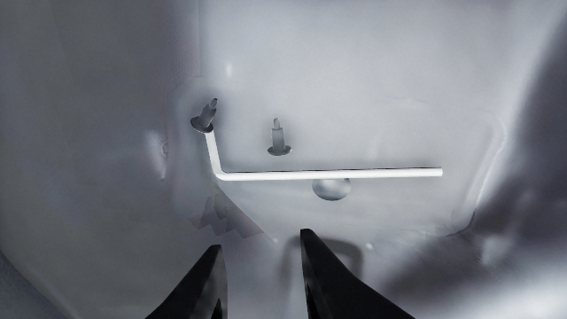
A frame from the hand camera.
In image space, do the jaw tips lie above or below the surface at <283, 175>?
Below
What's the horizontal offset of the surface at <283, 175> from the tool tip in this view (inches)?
Right: 0.5 in
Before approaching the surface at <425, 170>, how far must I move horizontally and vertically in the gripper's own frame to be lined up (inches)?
Right: 3.1 in; down: 0.6 in
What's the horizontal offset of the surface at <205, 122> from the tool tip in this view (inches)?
Left: 1.0 in
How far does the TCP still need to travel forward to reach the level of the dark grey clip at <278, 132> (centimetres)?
About 8.0 cm
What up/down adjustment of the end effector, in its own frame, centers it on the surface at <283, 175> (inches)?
Down: 1.0 in
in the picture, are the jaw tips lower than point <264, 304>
No
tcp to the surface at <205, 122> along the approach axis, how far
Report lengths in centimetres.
About 8.7 cm
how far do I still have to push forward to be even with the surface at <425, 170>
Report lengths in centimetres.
About 7.0 cm
